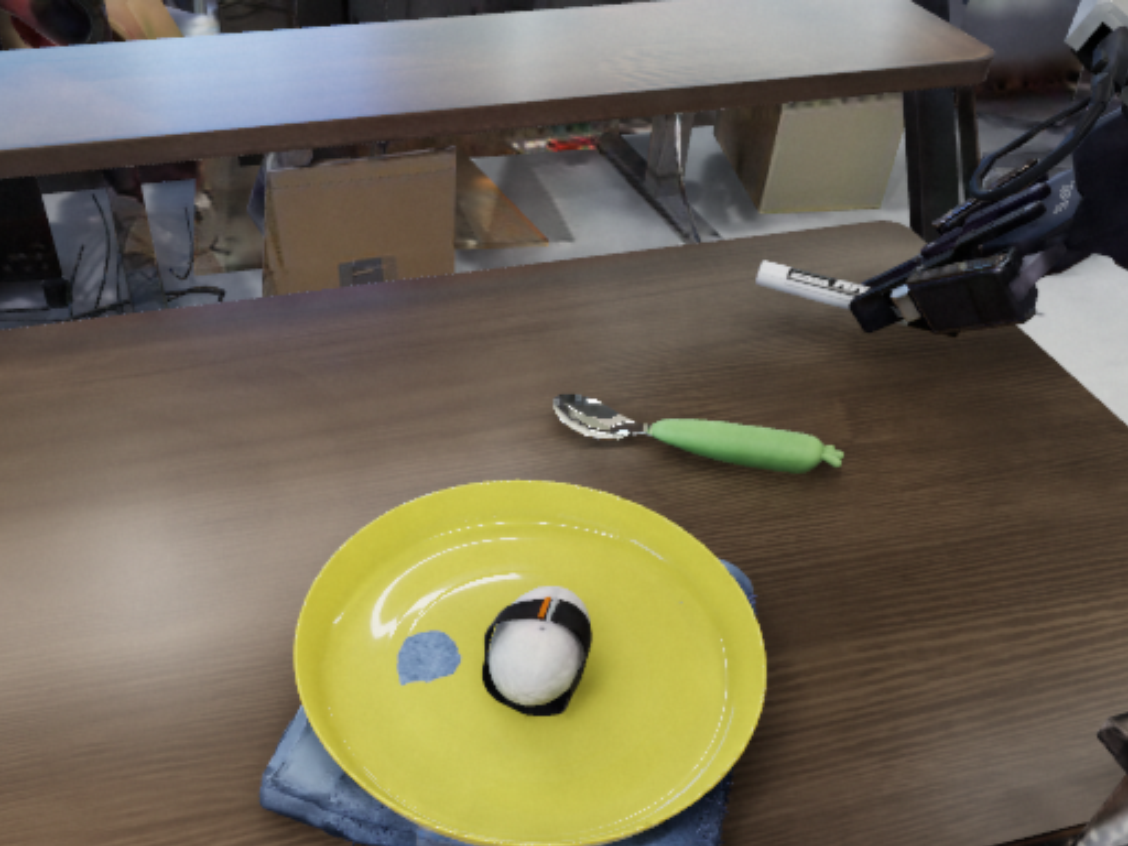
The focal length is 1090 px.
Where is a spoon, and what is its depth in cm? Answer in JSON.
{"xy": [692, 437], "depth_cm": 56.5}
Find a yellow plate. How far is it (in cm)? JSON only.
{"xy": [631, 776], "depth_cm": 40.2}
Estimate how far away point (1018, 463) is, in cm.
57.5
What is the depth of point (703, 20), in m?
0.684
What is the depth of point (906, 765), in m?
0.439
